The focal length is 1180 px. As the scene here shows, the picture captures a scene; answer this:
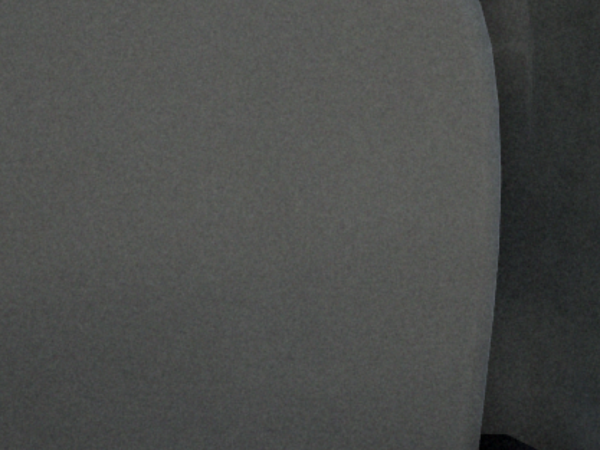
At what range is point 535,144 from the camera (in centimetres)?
9.4

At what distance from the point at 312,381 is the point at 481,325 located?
0.011m

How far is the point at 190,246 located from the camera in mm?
67

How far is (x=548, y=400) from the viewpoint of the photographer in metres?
0.105

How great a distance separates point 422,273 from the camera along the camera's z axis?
0.068 m

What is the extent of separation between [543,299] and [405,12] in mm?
46

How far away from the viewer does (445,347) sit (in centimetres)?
7.1

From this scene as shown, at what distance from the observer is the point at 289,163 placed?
65 mm

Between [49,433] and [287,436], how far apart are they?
0.048 feet

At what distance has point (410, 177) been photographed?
0.214ft

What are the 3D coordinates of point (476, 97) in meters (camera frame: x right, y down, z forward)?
(0.009, -0.007, 0.063)

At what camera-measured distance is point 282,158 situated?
0.064m

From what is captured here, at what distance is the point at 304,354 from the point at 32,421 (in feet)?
0.057

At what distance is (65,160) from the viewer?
0.210 ft

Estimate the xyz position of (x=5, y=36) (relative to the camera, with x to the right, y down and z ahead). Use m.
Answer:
(-0.015, -0.010, 0.060)

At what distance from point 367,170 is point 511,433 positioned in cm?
5.1

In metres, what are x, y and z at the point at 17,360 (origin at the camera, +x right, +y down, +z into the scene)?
(-0.017, 0.008, 0.070)
